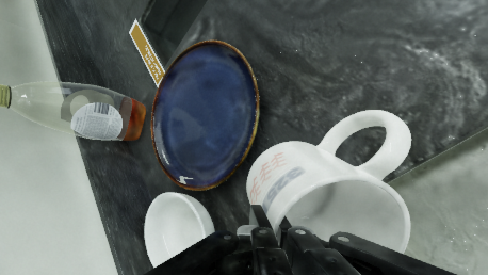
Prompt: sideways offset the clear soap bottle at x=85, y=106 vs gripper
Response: Left by 25 centimeters.

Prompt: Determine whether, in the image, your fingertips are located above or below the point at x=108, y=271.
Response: Above.

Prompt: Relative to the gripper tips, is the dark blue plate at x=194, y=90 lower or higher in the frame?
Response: Higher.

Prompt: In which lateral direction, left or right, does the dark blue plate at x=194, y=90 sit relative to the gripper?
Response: Left.

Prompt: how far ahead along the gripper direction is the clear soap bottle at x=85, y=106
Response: 26 centimeters.

